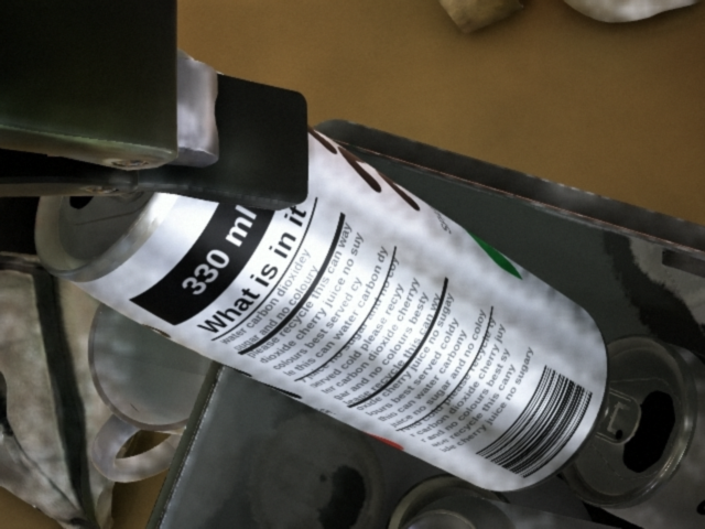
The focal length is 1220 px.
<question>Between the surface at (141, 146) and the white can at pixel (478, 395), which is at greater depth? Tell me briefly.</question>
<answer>the white can at pixel (478, 395)</answer>
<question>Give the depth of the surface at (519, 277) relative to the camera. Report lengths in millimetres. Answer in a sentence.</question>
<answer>The depth is 306 mm.</answer>
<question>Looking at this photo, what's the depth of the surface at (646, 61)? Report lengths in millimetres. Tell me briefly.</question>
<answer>Depth: 660 mm.</answer>
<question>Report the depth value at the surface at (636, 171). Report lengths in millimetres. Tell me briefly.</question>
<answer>Around 650 mm.</answer>
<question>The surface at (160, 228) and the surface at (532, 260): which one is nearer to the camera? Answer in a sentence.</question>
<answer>The surface at (160, 228) is the nearer one.</answer>
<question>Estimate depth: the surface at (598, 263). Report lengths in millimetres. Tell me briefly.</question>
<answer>334 mm from the camera.</answer>
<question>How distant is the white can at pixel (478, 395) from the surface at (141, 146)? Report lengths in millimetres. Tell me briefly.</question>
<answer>Just about 141 mm.</answer>
